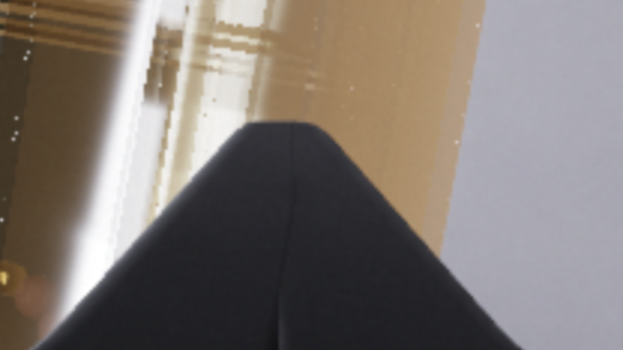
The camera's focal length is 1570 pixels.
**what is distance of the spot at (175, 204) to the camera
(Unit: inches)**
Roughly 2.5 inches

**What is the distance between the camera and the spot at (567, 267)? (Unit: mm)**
Roughly 179 millimetres

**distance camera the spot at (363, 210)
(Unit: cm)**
Roughly 6.2 centimetres

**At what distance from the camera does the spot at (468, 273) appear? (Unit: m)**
Roughly 0.182 metres

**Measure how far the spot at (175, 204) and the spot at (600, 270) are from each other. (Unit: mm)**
Roughly 122 millimetres

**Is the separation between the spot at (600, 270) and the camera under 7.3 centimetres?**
No

